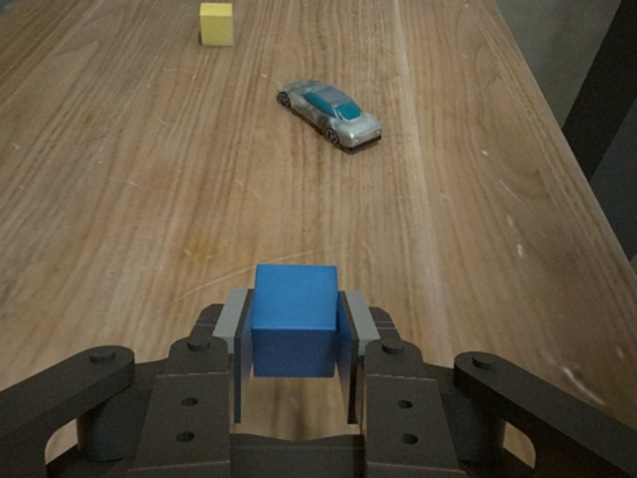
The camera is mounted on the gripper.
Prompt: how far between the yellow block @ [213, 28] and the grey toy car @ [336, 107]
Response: 15.5 cm.

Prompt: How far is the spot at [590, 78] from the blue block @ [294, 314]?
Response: 80.7 cm.

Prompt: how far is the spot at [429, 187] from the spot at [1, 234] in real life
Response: 24.0 cm.

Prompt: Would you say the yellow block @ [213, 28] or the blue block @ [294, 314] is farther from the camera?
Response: The yellow block.

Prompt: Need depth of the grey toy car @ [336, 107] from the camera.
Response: 34.3 cm.

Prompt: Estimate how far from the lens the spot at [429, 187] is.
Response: 32.2 cm.

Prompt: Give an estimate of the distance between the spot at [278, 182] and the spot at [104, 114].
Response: 13.7 cm.

